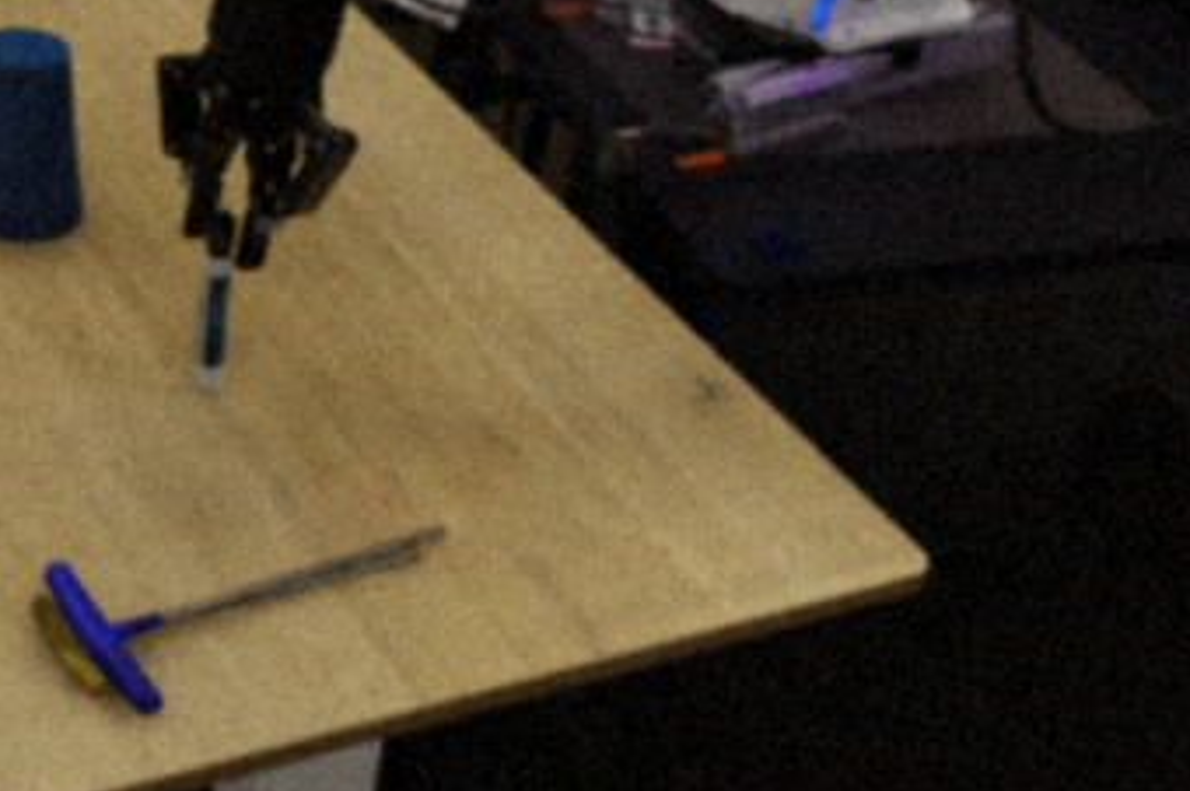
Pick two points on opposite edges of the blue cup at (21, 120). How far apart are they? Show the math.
True size ≈ 13.9 cm
Edge pixels: (21, 28), (21, 241)
Size in the image = 241 − 28 = 213 px
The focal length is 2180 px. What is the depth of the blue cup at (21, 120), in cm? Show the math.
Depth = focal length × true size ÷ size in the image = 2180 × 13.9 ÷ 213 = 142.3 cm
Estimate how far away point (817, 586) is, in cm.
130.2
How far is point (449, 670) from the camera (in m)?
1.190
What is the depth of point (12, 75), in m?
1.402
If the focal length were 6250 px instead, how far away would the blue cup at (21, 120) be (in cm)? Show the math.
Depth = focal length × true size ÷ size in the image = 6250 × 13.9 ÷ 213 = 407.9 cm
